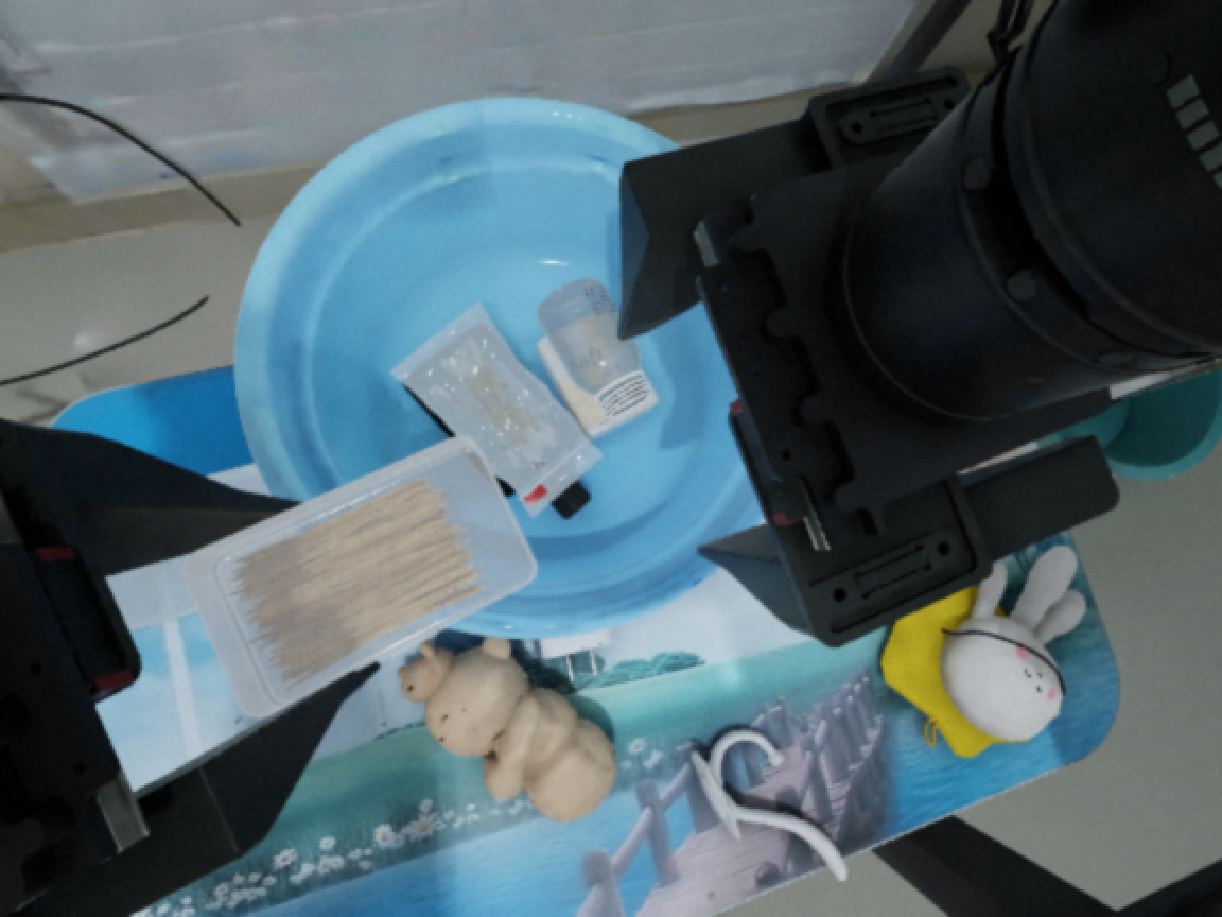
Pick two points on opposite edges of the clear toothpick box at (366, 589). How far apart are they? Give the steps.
True size ≈ 5.5 cm
Edges: (321, 494), (397, 653)
Size in pixels = sqrt((397 - 321)^2 + (653 - 494)^2) = 176 px
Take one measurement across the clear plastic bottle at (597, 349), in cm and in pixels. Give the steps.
True size ≈ 7.8 cm
Edges: (560, 286), (632, 409)
Size in pixels = sqrt((632 - 560)^2 + (409 - 286)^2) = 143 px
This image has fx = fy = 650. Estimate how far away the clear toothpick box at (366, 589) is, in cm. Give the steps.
Distance from the camera = focal length * true size / size in pixels = 650 * 5.5 / 176 = 20.3 cm
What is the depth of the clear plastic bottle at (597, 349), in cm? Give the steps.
Distance from the camera = focal length * true size / size in pixels = 650 * 7.8 / 143 = 35.5 cm
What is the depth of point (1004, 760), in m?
0.41
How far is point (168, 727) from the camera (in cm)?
33.4
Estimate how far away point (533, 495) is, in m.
0.35
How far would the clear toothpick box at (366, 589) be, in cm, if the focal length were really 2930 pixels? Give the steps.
Distance from the camera = focal length * true size / size in pixels = 2930 * 5.5 / 176 = 91.6 cm
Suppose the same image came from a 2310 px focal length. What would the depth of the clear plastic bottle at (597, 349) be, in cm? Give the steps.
Distance from the camera = focal length * true size / size in pixels = 2310 * 7.8 / 143 = 126.0 cm
